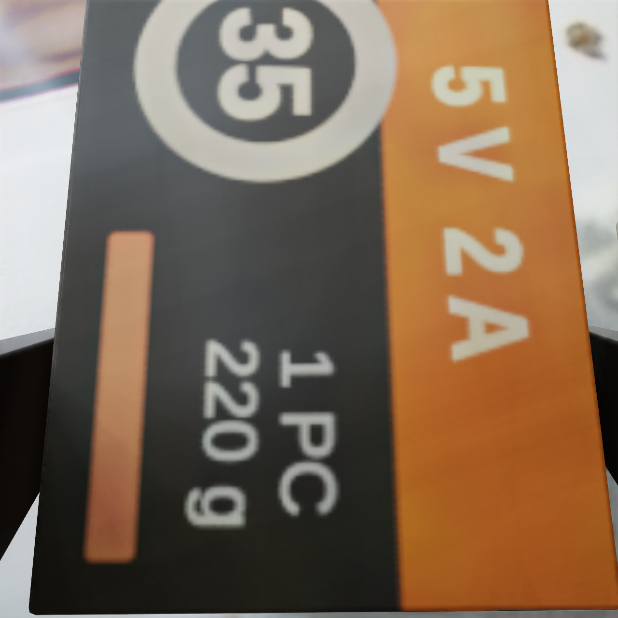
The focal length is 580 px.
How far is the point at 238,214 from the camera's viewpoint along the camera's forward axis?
0.086 metres

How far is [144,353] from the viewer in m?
0.082

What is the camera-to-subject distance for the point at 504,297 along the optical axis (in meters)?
0.083

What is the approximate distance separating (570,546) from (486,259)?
0.040 m

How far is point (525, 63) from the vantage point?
0.092 metres

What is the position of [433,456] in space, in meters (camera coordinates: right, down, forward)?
(0.017, 0.020, 0.078)

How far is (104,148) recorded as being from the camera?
0.089 m

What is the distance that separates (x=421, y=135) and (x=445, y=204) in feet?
0.039

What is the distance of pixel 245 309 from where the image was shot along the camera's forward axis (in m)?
0.083

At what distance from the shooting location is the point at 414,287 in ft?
0.275

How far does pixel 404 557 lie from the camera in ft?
0.247

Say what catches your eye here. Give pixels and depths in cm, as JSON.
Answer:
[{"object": "small product box", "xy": [392, 199], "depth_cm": 8.7}]

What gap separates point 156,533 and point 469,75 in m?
0.082

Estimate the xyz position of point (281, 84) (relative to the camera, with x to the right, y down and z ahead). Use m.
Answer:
(-0.004, -0.035, 0.091)
